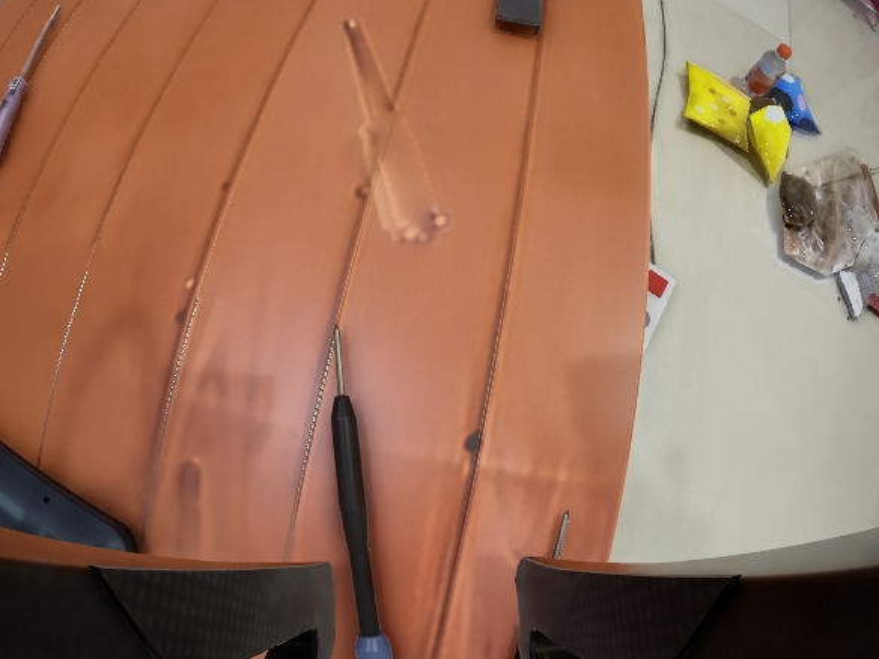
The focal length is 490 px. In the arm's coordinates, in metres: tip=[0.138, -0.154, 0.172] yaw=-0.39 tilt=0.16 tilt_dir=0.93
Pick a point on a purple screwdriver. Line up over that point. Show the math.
Purple screwdriver: at (18, 83)
Going straight down, the gripper lands at: (418, 509)
Gap right in the picture ≈ -0.239 m
Gap up in the picture ≈ 0.201 m
Picture right, in the arm's axes = (cos(yaw), sin(yaw)) = (cos(-0.39), sin(-0.39)) = (0.925, -0.380)
Picture up, in the arm's axes = (-sin(yaw), cos(yaw)) = (0.380, 0.925)
Move = gap right × picture right + gap up × picture up = -0.239 × (0.925, -0.380) + 0.201 × (0.380, 0.925) = (-0.145, 0.277) m
New position = tip + move = (0.138, -0.154) + (-0.145, 0.277) = (-0.007, 0.123) m
Distance to move = √((-0.145)² + 0.277²) = 0.313 m
Lined up before the move (within 0.02 m)? 0.313 ≥ 0.02, so no
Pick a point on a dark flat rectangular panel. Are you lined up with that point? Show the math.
Dark flat rectangular panel: at (85, 506)
Going straight down, the gripper lands at: (418, 509)
Gap right in the picture ≈ -0.130 m
Gap up in the picture ≈ -0.011 m
Picture right, in the arm's axes = (cos(yaw), sin(yaw)) = (cos(-0.39), sin(-0.39)) = (0.925, -0.380)
Picture up, in the arm's axes = (-sin(yaw), cos(yaw)) = (0.380, 0.925)
Move = gap right × picture right + gap up × picture up = -0.130 × (0.925, -0.380) + (-0.011) × (0.380, 0.925) = (-0.124, 0.039) m
New position = tip + move = (0.138, -0.154) + (-0.124, 0.039) = (0.014, -0.115) m
Distance to move = √((-0.124)² + 0.039²) = 0.130 m
Lined up (within 0.02 m)? 0.130 ≥ 0.02, so no
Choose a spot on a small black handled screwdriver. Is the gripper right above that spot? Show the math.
Small black handled screwdriver: at (377, 638)
Going straight down, the gripper lands at: (418, 509)
Gap right in the picture ≈ -0.015 m
Gap up in the picture ≈ -0.047 m
Picture right, in the arm's axes = (cos(yaw), sin(yaw)) = (cos(-0.39), sin(-0.39)) = (0.925, -0.380)
Picture up, in the arm's axes = (-sin(yaw), cos(yaw)) = (0.380, 0.925)
Move = gap right × picture right + gap up × picture up = -0.015 × (0.925, -0.380) + (-0.047) × (0.380, 0.925) = (-0.032, -0.038) m
New position = tip + move = (0.138, -0.154) + (-0.032, -0.038) = (0.106, -0.192) m
Distance to move = √((-0.032)² + (-0.038)²) = 0.050 m
Lined up (within 0.02 m)? 0.050 ≥ 0.02, so no
